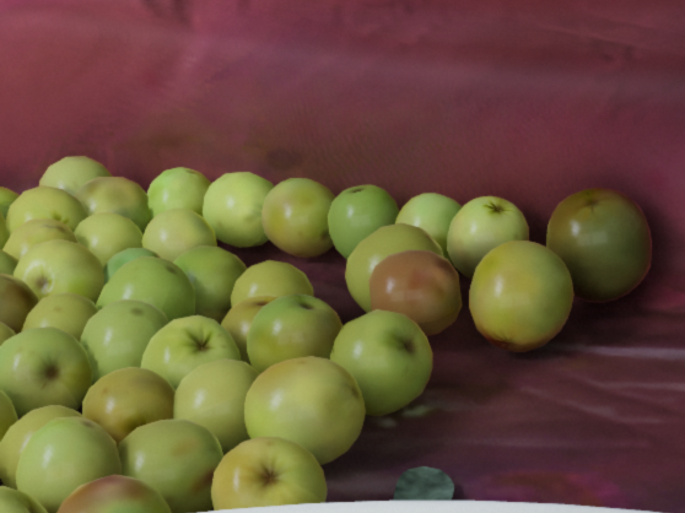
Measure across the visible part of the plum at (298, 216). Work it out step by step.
Physical size ≈ 3.2 cm
Opposite edges: (296, 256), (300, 178)
Size in the image = √((300 - 296)² + (256 - 178)²) = 78 px
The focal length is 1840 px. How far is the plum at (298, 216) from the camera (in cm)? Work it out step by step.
Depth = focal length · physical size / size in the image = 1840 · 3.2 / 78 = 75.5 cm
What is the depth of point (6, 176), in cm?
81.5
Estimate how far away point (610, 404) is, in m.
0.622
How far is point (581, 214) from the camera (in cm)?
66.9
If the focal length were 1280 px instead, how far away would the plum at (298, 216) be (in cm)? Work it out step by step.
Depth = focal length · physical size / size in the image = 1280 · 3.2 / 78 = 52.5 cm
